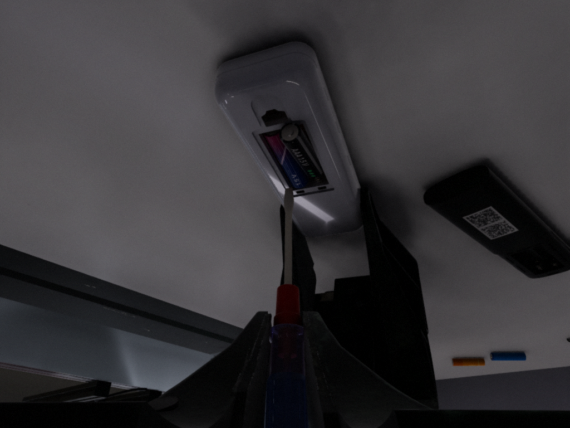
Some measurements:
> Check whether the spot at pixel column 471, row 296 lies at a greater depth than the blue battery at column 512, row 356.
no
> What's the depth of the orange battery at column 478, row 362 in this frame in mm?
584
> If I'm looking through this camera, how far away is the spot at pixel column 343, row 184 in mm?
219
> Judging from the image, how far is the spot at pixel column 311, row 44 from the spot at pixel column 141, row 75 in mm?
79
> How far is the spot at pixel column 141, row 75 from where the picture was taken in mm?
187
